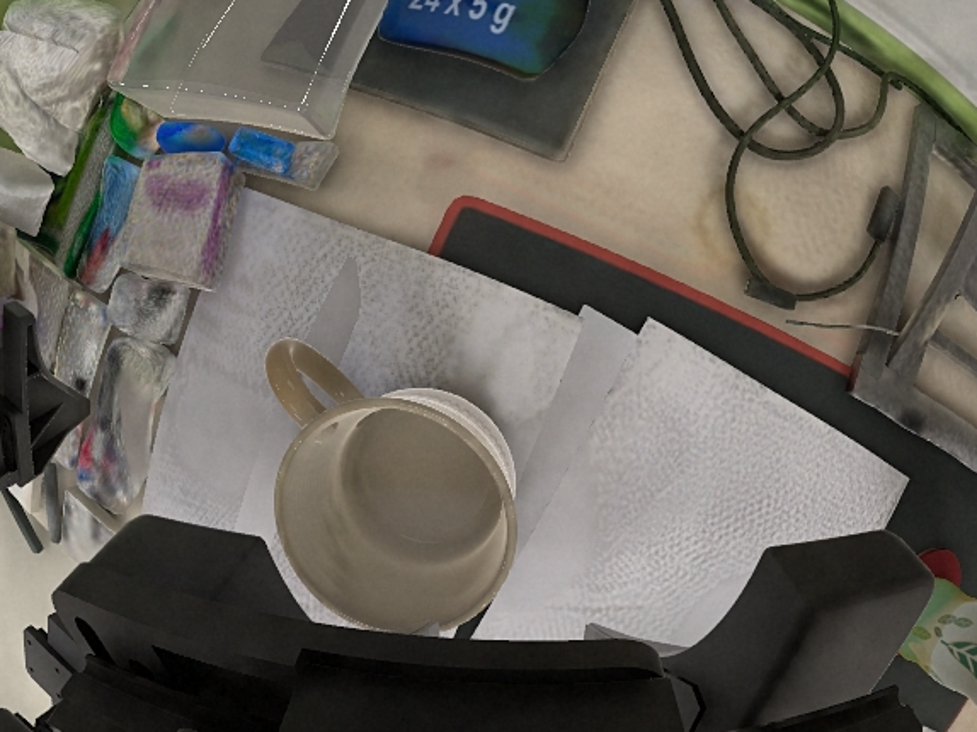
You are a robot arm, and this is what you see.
How should I move — left/right, up/down — so the gripper aims at the clear plastic box at <256, 5>, in cm? Use a full sentence.
The sideways and vertical offset from the gripper's axis to the clear plastic box at <256, 5> is 13.9 cm to the left and 24.2 cm up.

Determine the axial distance between the fingertips and the small blue box at <489, 17>. Use cm. Use a full sentence.
In the gripper's forward direction, the gap from the tips to the small blue box at <489, 17> measures 15.4 cm.

What side-to-side motion aligns the claw with the patterned ceramic cup, in cm? Use a full sentence.
The lateral move that lines the hand up with the patterned ceramic cup is 6.6 cm to the left.

Identify whether the small packet at <145, 305> is left or right of the gripper in the image. Use a full sentence.
To reach the small packet at <145, 305>, the hand has to go left.

What move in the plane perpendicular to the gripper's axis makes the tool tip face the small blue box at <489, 17> head-on, in cm? Use a full sentence.
The end effector points straight at the small blue box at <489, 17> after shifting 1.3 cm to the left and 22.2 cm up.

